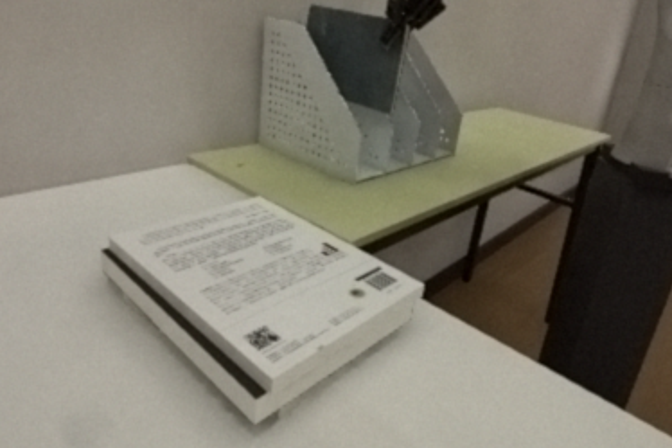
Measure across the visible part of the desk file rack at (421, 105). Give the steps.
Real span ~ 41.9 cm
Opposite edges: (260, 94), (461, 118)
Span in the image = sqrt((461 - 260)**2 + (118 - 94)**2) = 202 px
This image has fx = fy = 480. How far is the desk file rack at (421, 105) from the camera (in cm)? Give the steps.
Distance = focal length * real span / span in the image = 480 * 41.9 / 202 = 99.6 cm
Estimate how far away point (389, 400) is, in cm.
38.8
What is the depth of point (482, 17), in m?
1.478
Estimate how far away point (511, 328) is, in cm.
166.8
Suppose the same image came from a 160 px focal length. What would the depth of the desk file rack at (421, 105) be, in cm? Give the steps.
Distance = focal length * real span / span in the image = 160 * 41.9 / 202 = 33.2 cm
